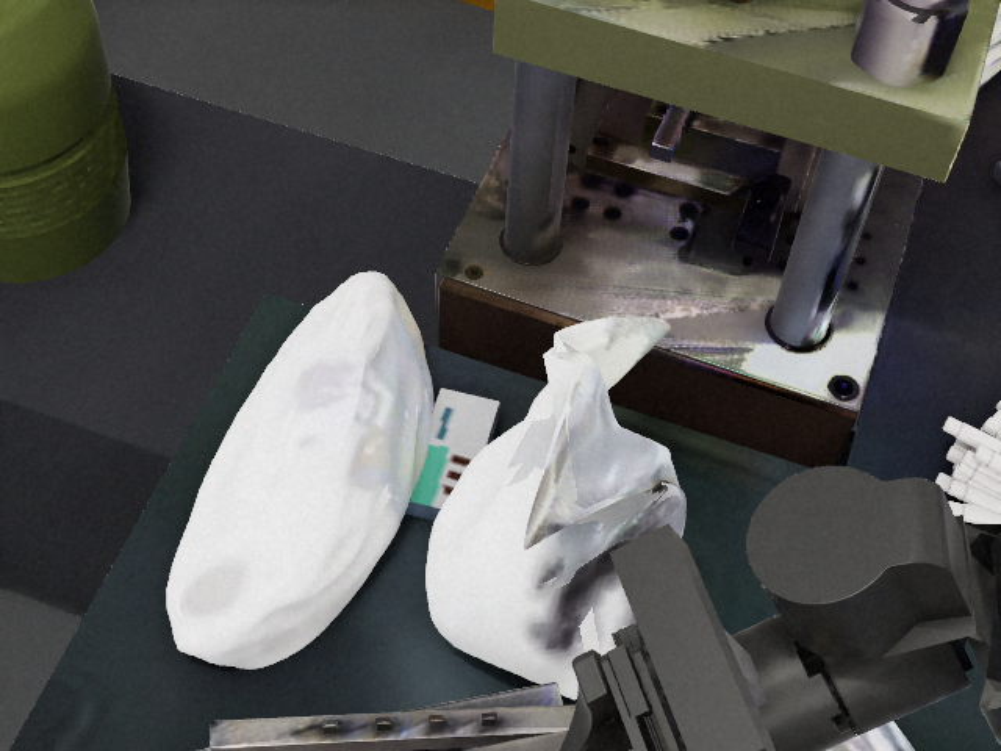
### If I'm looking through this camera, how far away is the white sack at (x=312, y=517)?
Close to 90.3 cm.

### Tell me the width of the white sack at (x=312, y=517) in the real world.
Just about 13.4 cm.

